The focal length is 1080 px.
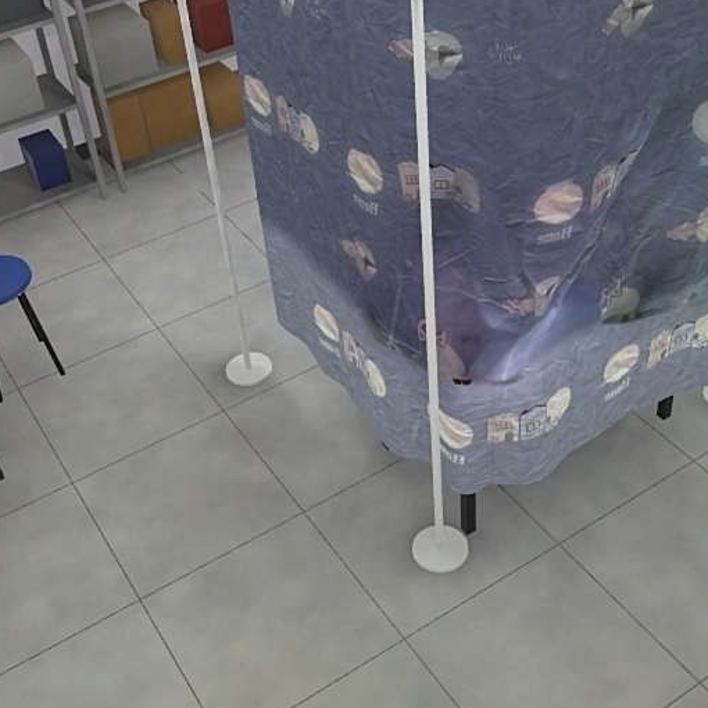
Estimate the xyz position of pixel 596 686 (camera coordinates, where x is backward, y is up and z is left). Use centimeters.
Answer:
(-312.8, -94.1, -68.7)

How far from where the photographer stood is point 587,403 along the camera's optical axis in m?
3.346

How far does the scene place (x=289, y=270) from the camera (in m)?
3.743

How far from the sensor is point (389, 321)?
124.88 inches

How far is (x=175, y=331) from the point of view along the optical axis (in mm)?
4454

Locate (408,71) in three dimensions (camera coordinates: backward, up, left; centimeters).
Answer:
(-258.7, 68.5, -13.3)

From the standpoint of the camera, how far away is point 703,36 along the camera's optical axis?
108.53 inches

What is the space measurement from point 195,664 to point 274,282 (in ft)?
4.378

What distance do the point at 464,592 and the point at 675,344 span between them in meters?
1.024

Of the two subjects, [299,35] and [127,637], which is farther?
[127,637]

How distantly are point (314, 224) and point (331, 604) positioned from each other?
1.179 meters

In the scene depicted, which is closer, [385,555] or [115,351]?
[385,555]

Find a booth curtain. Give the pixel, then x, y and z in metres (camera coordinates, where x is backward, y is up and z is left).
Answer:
(649, 258), at (-3.152, 0.278, -0.865)

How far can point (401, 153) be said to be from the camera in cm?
279.8

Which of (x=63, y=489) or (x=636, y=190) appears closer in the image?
(x=636, y=190)

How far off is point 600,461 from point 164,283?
2.039 metres

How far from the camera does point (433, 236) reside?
294.4 centimetres

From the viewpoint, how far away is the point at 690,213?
10.156ft
